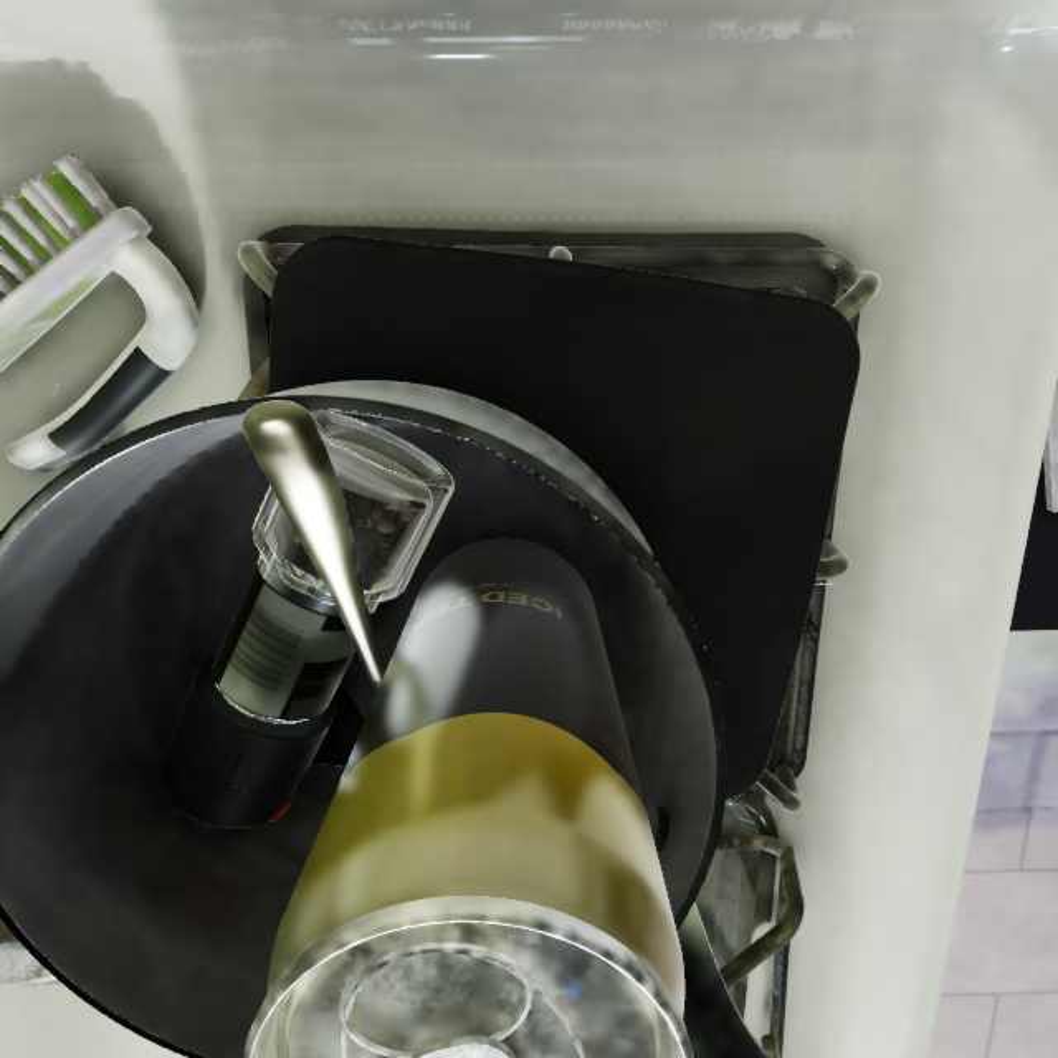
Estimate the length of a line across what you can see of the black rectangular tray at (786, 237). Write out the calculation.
Real size ~ 19.3 cm
Edge pixels: (262, 234), (816, 239)
Apparent size = sqrt((816 - 262)**2 + (239 - 234)**2) = 554 px
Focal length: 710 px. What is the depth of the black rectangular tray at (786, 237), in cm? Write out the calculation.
Distance from the camera = focal length * real size / apparent size = 710 * 19.3 / 554 = 24.7 cm
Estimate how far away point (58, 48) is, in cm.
22.2
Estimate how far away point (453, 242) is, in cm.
24.6
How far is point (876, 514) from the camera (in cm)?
27.6
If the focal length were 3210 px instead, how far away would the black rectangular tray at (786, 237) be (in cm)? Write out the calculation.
Distance from the camera = focal length * real size / apparent size = 3210 * 19.3 / 554 = 111.8 cm
